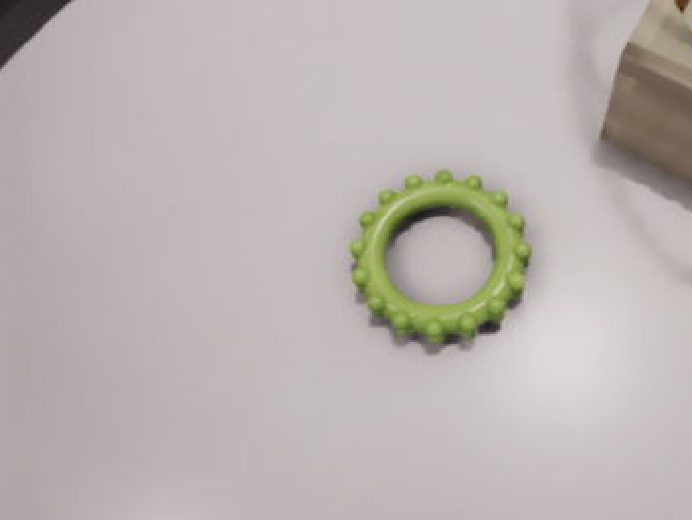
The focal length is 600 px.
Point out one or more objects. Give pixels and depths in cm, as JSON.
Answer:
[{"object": "small lime-green ring", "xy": [483, 206], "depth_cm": 21.8}]

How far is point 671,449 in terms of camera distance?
179 mm

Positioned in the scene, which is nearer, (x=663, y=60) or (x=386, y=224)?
(x=663, y=60)

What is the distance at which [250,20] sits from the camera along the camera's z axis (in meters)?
0.306

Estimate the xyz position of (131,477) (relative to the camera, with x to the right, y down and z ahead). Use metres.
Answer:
(-0.088, 0.086, 0.220)

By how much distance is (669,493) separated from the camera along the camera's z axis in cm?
17.3

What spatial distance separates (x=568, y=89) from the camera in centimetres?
24.5

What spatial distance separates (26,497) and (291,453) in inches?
5.12

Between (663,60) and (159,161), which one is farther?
(159,161)

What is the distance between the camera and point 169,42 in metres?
0.315

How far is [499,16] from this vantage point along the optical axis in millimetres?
270

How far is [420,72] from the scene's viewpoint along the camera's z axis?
0.872ft

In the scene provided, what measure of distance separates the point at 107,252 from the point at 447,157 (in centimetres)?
16.0

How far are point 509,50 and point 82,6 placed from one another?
28.3cm

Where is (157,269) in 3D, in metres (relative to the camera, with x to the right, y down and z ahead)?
(-0.083, 0.004, 0.255)

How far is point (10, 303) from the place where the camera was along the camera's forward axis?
0.269m

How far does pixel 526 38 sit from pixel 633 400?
173 mm

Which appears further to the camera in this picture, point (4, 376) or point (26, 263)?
point (26, 263)
